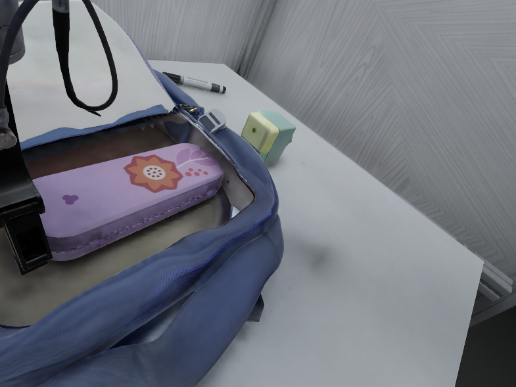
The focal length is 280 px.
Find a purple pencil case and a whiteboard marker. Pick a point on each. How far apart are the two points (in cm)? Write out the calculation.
Purple pencil case: pixel (135, 202), depth ≈ 27.5 cm
Whiteboard marker: pixel (197, 85), depth ≈ 61.6 cm
Difference across the image ≈ 24.2 cm
Depth difference = 61.6 - 27.5 = 34.1 cm
Straight-line distance = sqrt(difference across the image^2 + depth difference^2) = sqrt(24.2^2 + 34.1^2) = 41.8 cm
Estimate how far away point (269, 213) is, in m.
0.26
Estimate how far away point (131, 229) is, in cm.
27.7
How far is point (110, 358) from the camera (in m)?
0.16
